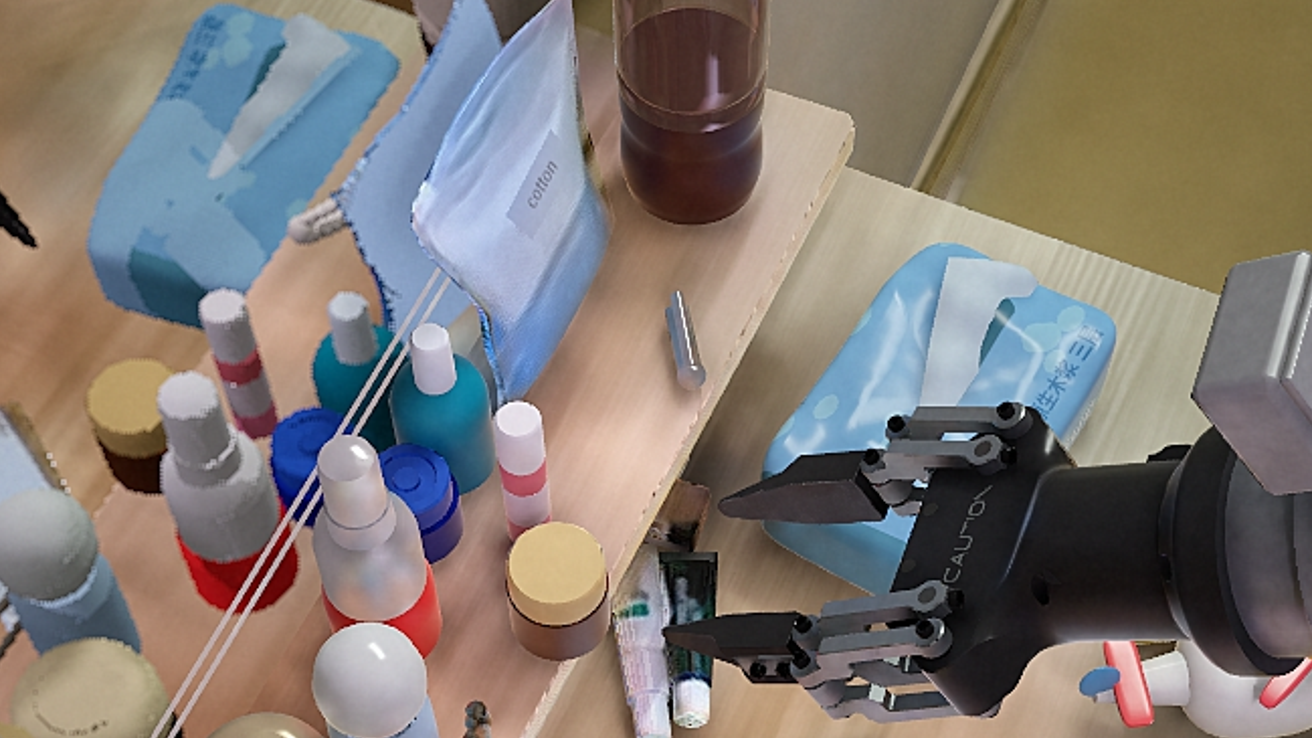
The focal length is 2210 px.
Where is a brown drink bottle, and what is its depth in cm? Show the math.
Pixel: (668, 148)
Edge pixels: (621, 109), (763, 109)
Size in pixels = 763 - 621 = 142 px
Actual size ~ 5.3 cm
Distance from the camera = focal length * actual size / size in pixels = 2210 * 5.3 / 142 = 82.5 cm
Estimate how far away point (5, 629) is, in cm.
57.9
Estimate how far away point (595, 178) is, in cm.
83.1
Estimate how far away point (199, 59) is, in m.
0.56
